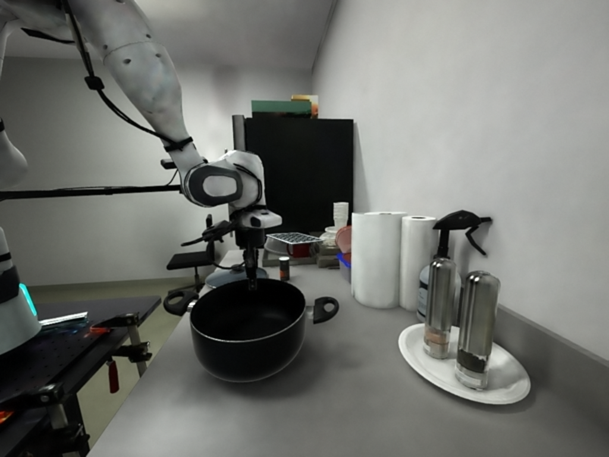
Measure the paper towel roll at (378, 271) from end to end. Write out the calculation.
Physical span ≈ 29.6 cm
Opposite edges: (377, 307), (380, 211)
Apparent span = √((380 − 377)² + (307 − 211)²) = 96 px
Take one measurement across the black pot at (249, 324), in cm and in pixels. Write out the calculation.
Physical span ≈ 27.4 cm
Opposite edges: (192, 340), (335, 314)
Apparent span = √((335 − 192)² + (340 − 314)²) = 145 px
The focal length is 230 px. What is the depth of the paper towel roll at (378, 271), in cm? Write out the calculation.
Distance = focal length × physical span / apparent span = 230 × 29.6 / 96 = 70.9 cm
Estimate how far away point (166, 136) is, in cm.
53.1
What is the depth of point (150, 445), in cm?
35.1
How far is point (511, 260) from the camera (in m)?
0.512
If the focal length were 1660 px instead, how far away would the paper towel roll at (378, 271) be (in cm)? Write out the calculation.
Distance = focal length × physical span / apparent span = 1660 × 29.6 / 96 = 511.8 cm
